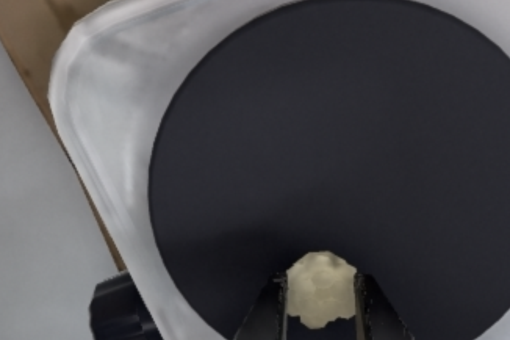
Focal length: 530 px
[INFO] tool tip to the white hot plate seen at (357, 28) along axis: 4.1 centimetres.
